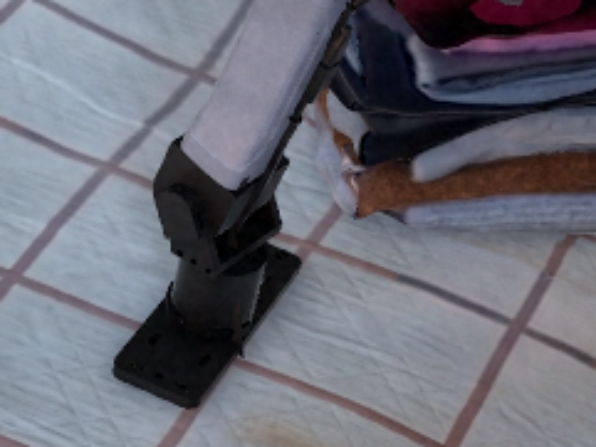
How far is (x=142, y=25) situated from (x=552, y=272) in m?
0.429

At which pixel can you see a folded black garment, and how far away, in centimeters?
(387, 137), 187.8 centimeters

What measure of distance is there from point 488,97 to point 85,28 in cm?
40.8

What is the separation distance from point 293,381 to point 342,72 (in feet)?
0.821

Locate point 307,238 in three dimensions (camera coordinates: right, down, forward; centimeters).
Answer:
(0.8, 1.2, 190.4)

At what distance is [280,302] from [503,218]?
8.53 inches

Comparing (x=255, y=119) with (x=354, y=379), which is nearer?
(x=255, y=119)

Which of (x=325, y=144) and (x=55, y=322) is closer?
(x=55, y=322)

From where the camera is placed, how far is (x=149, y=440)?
5.530 ft

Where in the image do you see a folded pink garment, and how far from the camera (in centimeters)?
(434, 35), 178.3 centimeters

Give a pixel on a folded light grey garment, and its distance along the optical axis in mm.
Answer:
(503,154), 1904 mm

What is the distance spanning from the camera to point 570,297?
190.4cm

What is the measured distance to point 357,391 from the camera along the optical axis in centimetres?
176.5

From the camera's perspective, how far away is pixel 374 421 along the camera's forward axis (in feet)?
5.719

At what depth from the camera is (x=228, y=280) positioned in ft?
5.709

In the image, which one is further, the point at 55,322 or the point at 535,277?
the point at 535,277

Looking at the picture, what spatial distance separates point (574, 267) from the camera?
6.358ft

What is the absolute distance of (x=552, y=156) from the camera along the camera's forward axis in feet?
6.289

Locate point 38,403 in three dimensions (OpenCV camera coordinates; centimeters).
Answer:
(-18.1, 12.6, 169.5)

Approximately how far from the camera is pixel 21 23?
2.062m
